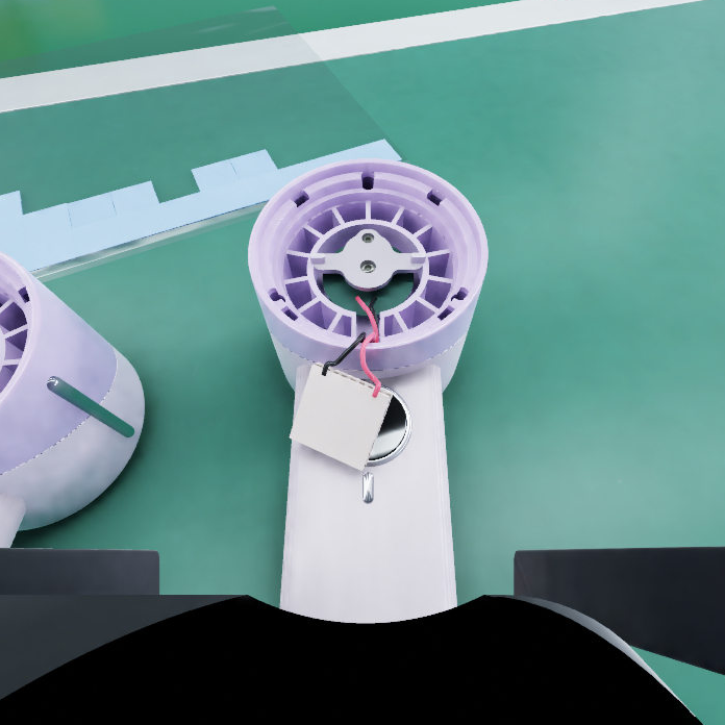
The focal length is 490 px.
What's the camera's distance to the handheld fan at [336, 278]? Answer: Roughly 143 mm.
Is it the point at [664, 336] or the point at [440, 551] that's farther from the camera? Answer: The point at [664, 336].
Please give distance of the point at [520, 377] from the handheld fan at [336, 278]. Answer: Roughly 79 mm.
